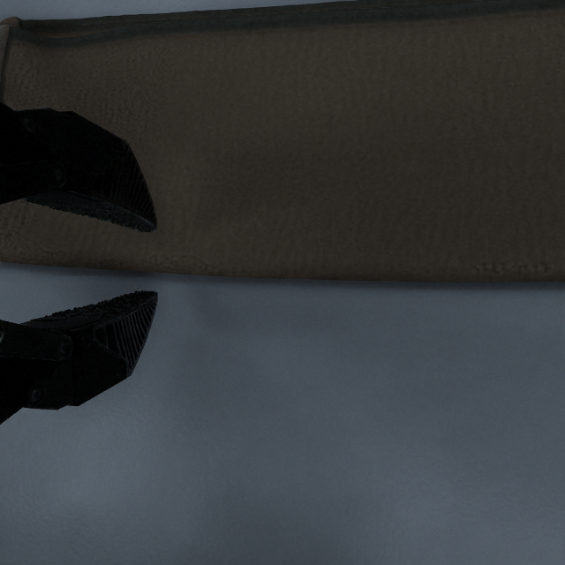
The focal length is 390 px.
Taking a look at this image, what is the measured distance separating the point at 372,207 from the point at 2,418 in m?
0.181

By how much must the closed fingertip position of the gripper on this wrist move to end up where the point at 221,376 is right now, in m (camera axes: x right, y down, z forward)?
(0.037, 0.062, 0.010)

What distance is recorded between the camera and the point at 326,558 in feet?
0.625

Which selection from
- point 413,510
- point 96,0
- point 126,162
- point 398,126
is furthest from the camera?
point 96,0

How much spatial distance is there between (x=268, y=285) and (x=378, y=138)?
0.103 m

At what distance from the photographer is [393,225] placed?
0.206 meters

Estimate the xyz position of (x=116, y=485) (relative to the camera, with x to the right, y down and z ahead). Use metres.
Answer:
(-0.089, 0.109, 0.207)

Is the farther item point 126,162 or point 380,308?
point 380,308

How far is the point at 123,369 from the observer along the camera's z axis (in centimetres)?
15.0

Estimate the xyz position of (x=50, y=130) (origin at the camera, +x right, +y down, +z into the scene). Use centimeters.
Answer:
(-6.6, -4.3, 11.0)

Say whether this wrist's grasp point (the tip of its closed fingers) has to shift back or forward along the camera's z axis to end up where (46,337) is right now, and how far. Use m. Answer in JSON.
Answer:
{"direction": "back", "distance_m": 0.090}

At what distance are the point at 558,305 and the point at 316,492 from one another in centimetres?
15.5

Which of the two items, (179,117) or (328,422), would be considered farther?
(179,117)

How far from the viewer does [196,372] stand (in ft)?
0.695

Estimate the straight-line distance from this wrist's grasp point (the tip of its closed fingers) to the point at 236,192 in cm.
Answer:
6.2

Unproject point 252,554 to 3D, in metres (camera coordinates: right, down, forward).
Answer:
(-0.015, 0.137, 0.195)

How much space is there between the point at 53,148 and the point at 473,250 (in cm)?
18.8

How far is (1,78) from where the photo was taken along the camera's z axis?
0.249 m

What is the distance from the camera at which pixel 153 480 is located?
20.6 cm

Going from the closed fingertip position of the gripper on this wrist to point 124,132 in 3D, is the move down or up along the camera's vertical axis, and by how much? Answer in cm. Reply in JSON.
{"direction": "up", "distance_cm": 7.9}

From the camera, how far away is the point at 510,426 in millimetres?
190

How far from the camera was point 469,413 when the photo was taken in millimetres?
193

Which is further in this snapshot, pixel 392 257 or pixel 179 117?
pixel 179 117

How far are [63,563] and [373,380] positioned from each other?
19.0 centimetres

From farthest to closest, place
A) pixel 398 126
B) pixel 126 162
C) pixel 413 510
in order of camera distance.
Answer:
pixel 398 126 > pixel 413 510 > pixel 126 162

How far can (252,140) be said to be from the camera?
8.82 inches

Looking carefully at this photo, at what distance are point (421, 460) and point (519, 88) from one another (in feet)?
0.670
